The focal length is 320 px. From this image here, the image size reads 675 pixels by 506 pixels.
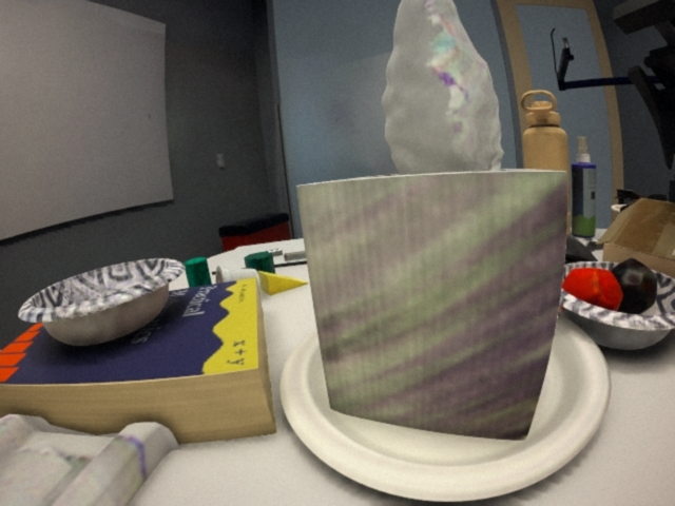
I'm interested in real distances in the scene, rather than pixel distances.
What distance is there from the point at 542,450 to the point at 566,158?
0.540m

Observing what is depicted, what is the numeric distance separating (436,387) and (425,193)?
3.52 inches

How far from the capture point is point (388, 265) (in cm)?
13.1

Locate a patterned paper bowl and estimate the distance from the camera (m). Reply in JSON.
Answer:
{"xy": [69, 309], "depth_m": 0.142}

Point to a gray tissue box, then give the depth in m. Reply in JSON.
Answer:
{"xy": [451, 333], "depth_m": 0.126}

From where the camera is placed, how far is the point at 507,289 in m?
0.110

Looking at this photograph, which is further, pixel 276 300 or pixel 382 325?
pixel 276 300

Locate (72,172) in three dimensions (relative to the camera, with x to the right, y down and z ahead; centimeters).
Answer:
(-125.3, -38.1, 109.5)

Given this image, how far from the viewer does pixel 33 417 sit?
0.114 metres

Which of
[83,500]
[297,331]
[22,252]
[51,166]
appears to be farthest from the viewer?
[51,166]

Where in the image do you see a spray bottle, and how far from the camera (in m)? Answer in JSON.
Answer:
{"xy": [581, 187], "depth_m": 0.447}

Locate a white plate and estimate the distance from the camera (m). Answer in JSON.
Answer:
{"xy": [473, 475], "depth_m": 0.098}

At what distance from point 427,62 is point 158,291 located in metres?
0.221

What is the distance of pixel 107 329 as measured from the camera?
166mm

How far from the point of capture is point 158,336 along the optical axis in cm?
18.3

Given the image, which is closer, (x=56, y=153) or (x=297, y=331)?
(x=297, y=331)

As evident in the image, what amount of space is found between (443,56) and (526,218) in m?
0.082

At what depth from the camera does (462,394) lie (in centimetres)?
13.0

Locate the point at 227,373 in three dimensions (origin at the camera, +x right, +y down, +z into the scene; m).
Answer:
(-0.055, 0.060, 0.143)

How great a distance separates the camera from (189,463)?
131 millimetres

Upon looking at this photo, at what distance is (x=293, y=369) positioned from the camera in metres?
0.196
